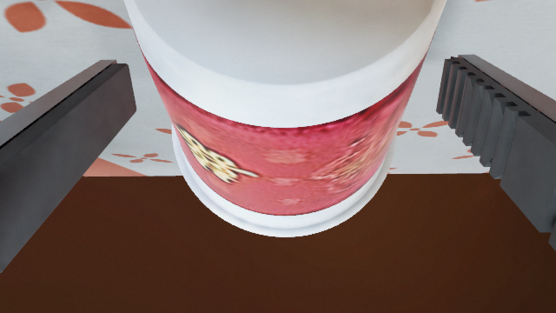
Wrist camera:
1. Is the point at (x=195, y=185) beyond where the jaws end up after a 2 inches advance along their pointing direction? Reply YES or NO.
NO
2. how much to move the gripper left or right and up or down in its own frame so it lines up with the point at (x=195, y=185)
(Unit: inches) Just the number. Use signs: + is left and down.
1.1, 1.6
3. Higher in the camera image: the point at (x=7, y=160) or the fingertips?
the fingertips
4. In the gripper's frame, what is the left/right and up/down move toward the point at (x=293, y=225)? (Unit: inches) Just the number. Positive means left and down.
-0.1, 1.8
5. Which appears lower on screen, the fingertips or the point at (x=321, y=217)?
the point at (x=321, y=217)
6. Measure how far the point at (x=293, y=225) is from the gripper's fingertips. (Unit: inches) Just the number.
1.9
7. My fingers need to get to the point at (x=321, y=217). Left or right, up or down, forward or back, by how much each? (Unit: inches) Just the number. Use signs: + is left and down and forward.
-0.4, 1.7, 0.3
